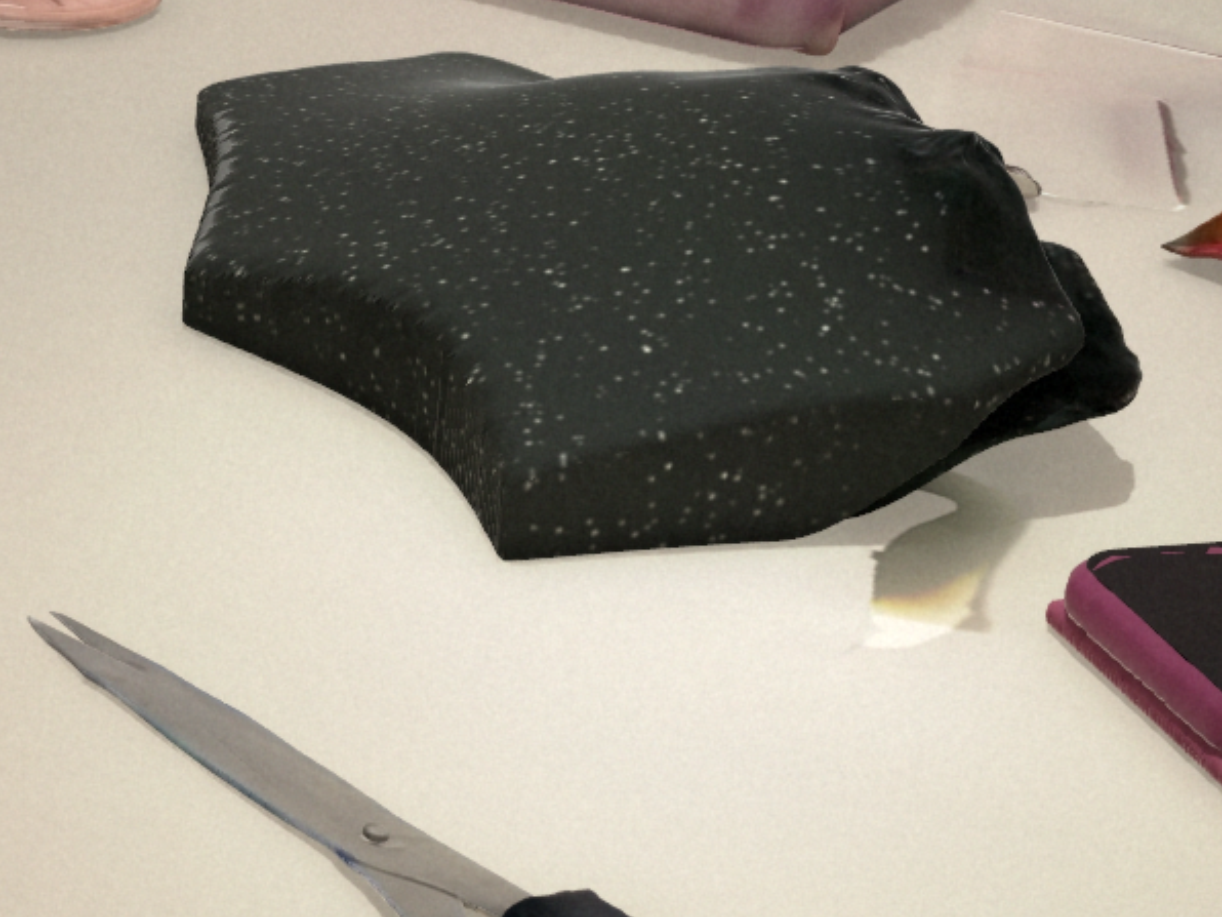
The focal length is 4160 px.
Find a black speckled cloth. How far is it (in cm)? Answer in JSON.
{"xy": [710, 290], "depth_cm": 82.1}
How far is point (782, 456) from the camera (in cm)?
79.8
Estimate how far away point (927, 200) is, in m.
0.842
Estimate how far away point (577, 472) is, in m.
0.783
